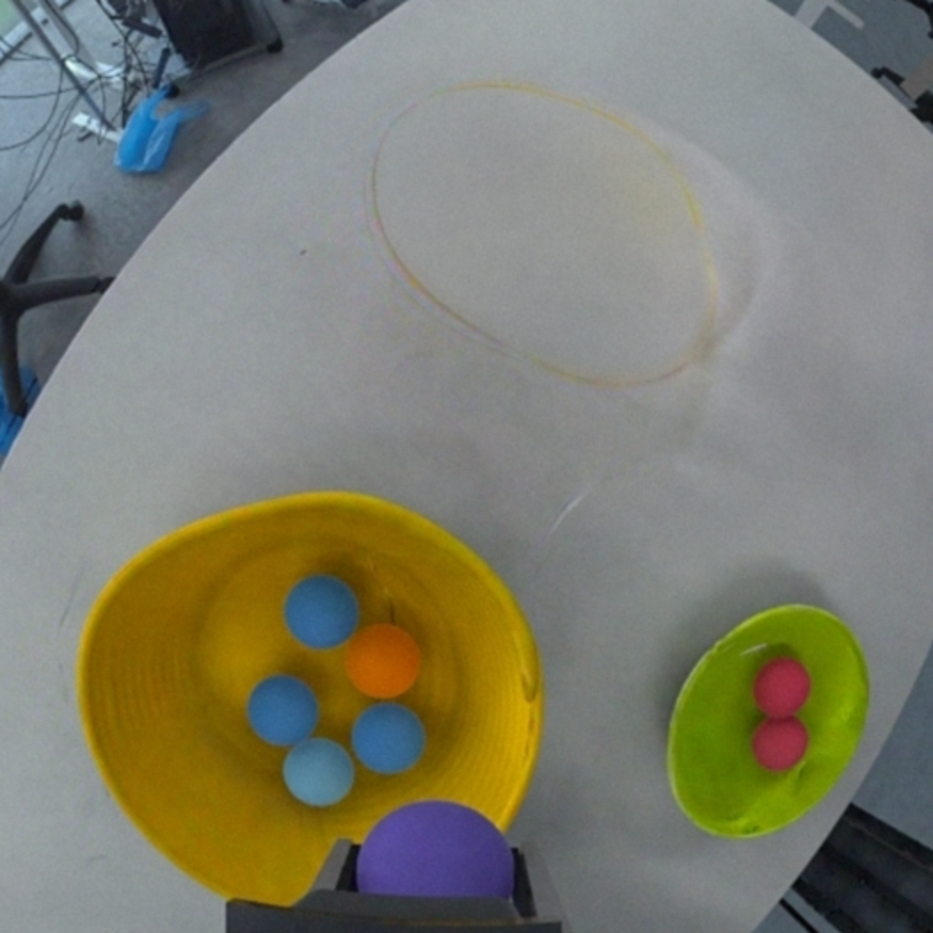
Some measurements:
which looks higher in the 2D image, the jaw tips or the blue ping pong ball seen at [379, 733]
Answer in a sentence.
The blue ping pong ball seen at [379, 733] is higher in the 2D image.

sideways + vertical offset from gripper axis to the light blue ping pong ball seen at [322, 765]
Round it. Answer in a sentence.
Move 6 centimeters left and 3 centimeters down.

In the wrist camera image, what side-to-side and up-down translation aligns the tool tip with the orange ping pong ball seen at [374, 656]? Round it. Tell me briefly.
Roughly 4 centimeters left and 3 centimeters up.

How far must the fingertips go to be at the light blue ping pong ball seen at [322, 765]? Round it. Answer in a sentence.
The gap is 15 centimeters.

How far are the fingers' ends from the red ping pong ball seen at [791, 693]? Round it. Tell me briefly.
Around 25 centimeters, I'd say.

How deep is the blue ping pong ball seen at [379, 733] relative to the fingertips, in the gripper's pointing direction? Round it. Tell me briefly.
Estimated 13 centimeters.

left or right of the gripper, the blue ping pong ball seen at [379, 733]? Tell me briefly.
Left, as far as I can tell.

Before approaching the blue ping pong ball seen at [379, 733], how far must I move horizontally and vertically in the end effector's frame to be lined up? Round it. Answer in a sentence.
Move 3 centimeters left and 1 centimeter down.

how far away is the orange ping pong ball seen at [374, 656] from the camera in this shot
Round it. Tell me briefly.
About 25 centimeters.

